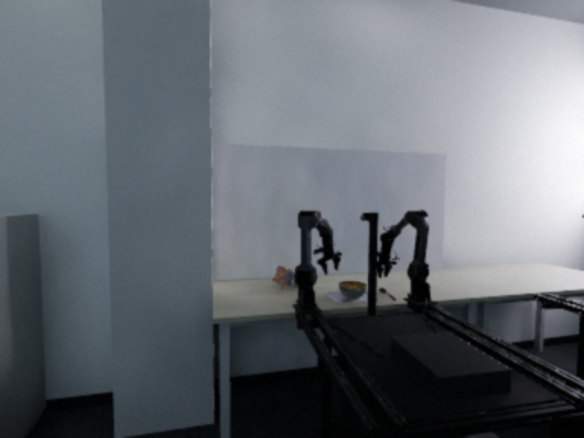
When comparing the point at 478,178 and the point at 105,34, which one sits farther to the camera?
the point at 478,178

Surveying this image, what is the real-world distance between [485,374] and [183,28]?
77.52 inches

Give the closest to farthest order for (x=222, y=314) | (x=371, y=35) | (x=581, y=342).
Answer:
(x=222, y=314) < (x=581, y=342) < (x=371, y=35)

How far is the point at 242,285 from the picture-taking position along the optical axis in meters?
1.995

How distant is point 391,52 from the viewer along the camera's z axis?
7.620 feet

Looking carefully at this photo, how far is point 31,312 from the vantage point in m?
1.745

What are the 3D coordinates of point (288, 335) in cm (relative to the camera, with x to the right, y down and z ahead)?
(-2.7, 82.8, 226.1)

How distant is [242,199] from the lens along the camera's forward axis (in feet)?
6.961

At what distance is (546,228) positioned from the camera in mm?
2767

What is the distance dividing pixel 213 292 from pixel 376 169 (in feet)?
4.692

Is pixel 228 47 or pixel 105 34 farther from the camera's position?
pixel 228 47

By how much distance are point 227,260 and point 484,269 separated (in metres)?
1.966

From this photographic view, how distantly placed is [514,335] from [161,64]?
3353 millimetres

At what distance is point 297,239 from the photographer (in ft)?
7.308

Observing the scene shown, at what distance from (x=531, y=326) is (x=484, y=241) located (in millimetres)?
933

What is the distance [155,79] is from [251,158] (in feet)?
2.370

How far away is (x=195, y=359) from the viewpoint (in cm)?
178.0

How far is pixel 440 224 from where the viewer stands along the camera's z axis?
250.7cm

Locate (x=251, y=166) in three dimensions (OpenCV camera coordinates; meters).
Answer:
(-0.270, -0.351, 2.127)

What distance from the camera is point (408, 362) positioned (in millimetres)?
988

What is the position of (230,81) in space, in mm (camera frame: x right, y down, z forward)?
(-400, -894, 2064)

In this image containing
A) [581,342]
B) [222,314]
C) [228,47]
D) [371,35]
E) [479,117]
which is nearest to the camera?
[222,314]
